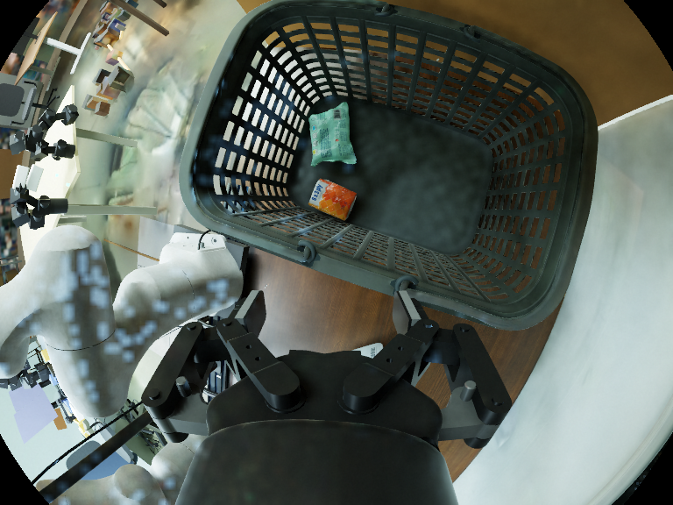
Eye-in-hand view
Give me the range from the camera to the mint green wipes packet at (326, 145). Give it in cm.
Answer:
43.6 cm
Need to know how much deeper the grey plastic basket at (440, 163) is than the surface at (155, 382). Give it in cm.
Answer:
35.8 cm
Estimate depth: the orange tissue pack at (321, 198). Give it in cm.
Answer:
45.7 cm
Is it the surface at (262, 89) or the surface at (392, 266) that's closer to the camera?
Answer:
The surface at (392, 266)
quick check: the surface at (179, 458) or the surface at (195, 140) closer to cam?
Answer:
The surface at (195, 140)
Please report the distance between the lens and the surface at (478, 491). Give it in cm.
Answer:
41.5 cm
